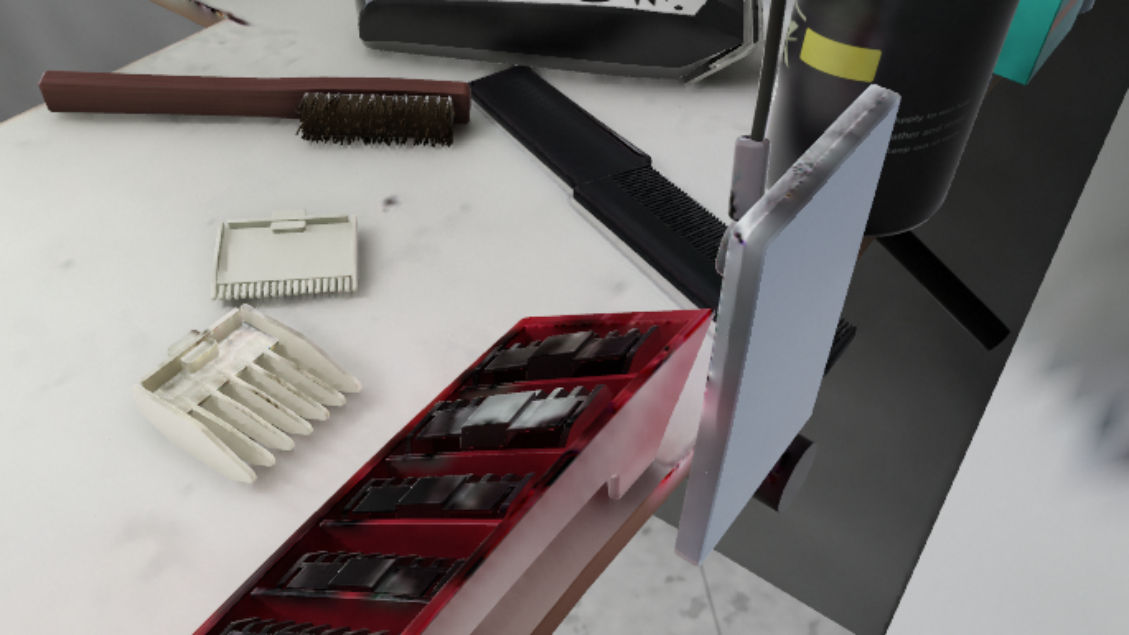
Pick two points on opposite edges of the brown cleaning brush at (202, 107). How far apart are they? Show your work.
Physical span ≈ 17.0 cm
Edge pixels: (46, 104), (471, 113)
Span in pixels = sqrt((471 - 46)^2 + (113 - 104)^2) = 425 px
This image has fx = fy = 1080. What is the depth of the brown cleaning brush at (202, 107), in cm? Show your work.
Distance from the camera = focal length * physical span / span in pixels = 1080 * 17.0 / 425 = 43.2 cm
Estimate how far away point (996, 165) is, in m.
0.934
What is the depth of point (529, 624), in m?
0.284
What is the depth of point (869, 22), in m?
0.346
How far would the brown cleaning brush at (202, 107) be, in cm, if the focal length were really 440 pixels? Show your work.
Distance from the camera = focal length * physical span / span in pixels = 440 * 17.0 / 425 = 17.6 cm
